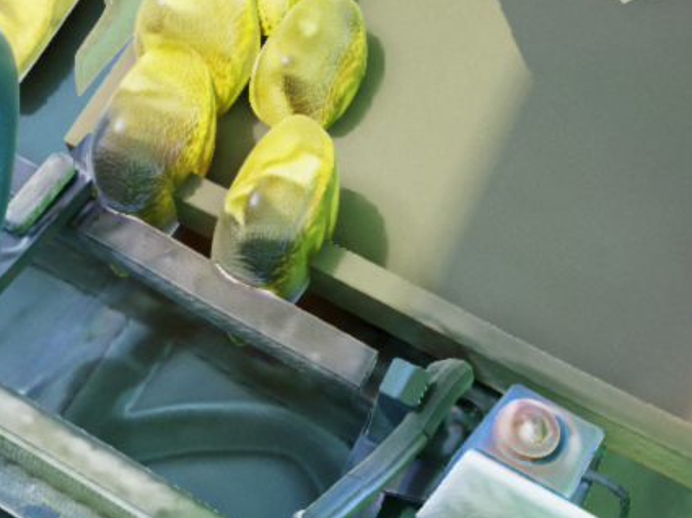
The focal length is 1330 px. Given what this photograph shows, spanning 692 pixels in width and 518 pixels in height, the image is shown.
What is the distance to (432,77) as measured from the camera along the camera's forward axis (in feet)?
2.58

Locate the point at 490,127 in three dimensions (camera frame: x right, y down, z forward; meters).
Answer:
(0.085, -0.077, 0.779)

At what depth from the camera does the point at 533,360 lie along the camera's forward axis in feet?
2.26

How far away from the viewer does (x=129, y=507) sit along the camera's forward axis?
59.2 cm

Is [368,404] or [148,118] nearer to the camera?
[148,118]

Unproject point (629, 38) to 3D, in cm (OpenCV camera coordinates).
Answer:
(17.8, -13.9, 84.1)

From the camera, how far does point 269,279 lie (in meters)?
0.67

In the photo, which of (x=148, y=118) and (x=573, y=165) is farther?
(x=573, y=165)

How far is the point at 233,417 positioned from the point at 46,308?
124mm

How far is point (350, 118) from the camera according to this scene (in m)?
0.76

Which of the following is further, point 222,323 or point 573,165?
point 573,165

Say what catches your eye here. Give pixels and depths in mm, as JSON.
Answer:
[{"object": "sealed yellow pack", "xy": [155, 5], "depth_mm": 685}, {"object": "blue sealing machine", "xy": [538, 471], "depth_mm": 592}]

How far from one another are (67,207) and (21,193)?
0.03 metres

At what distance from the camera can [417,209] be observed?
0.74m

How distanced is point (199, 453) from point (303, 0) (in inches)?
10.19

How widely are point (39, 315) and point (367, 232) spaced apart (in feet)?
0.63

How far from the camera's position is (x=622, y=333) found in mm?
743

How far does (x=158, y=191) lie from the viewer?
677 mm
